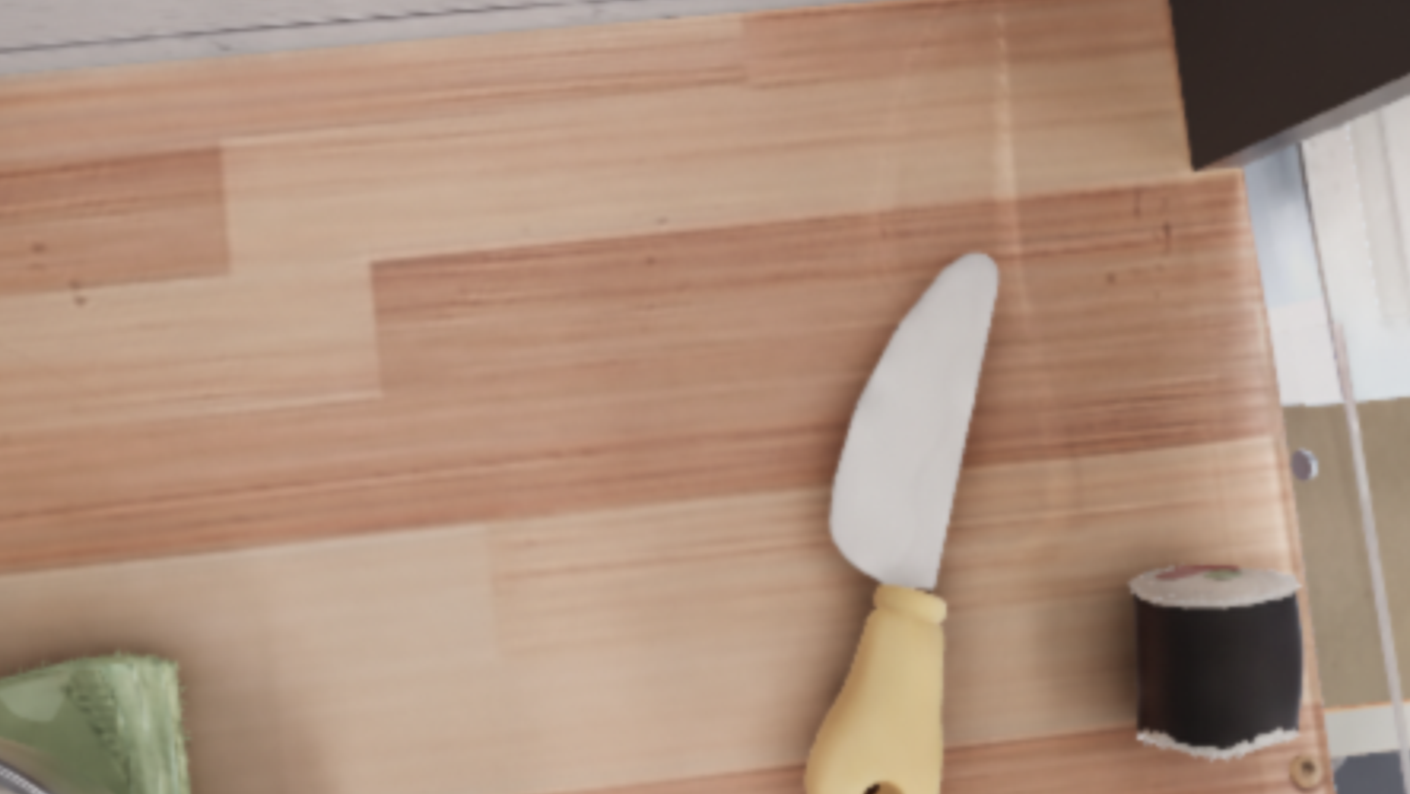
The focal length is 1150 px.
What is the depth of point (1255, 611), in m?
0.23
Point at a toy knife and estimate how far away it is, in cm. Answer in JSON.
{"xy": [916, 408], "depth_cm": 25.1}
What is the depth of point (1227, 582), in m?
0.23
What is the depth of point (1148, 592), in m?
0.24
